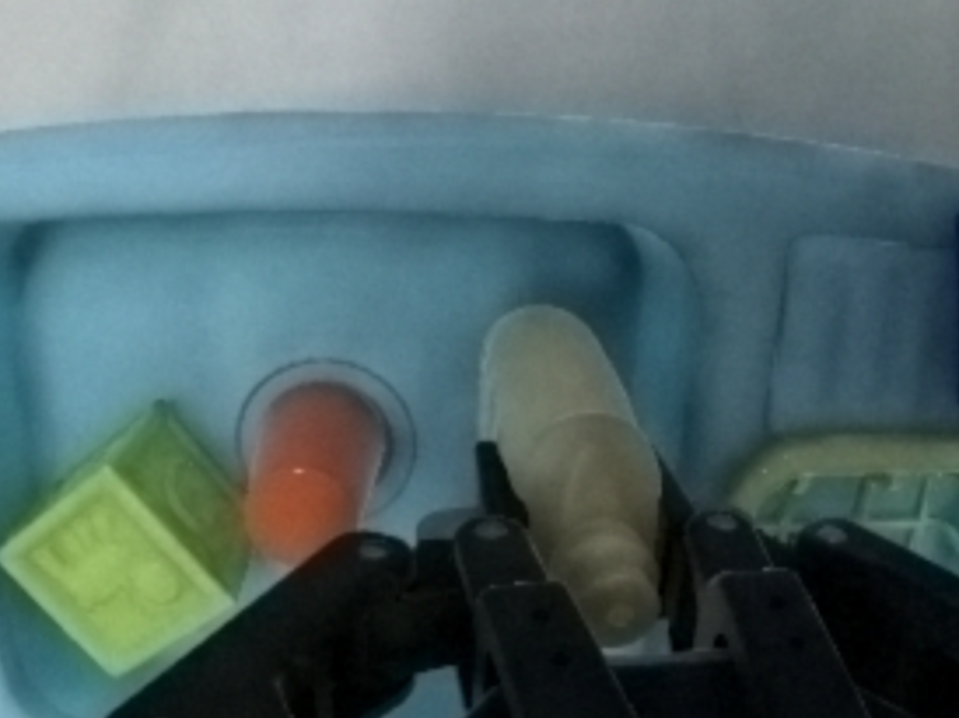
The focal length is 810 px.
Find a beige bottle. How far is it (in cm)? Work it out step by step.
Position in the image: (610, 464)
Edge pixels: (525, 500), (646, 439)
Size in pixels = √((646 - 525)² + (500 - 439)²) = 136 px
Physical size ≈ 2.4 cm
Depth = focal length · physical size / size in pixels = 810 · 2.4 / 136 = 14.3 cm
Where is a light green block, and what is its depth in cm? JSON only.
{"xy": [110, 565], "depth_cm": 21.4}
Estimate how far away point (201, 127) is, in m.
0.167
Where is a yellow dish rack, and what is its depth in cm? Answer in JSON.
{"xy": [775, 467], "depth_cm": 18.6}
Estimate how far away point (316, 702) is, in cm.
10.2
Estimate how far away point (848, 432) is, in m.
0.188
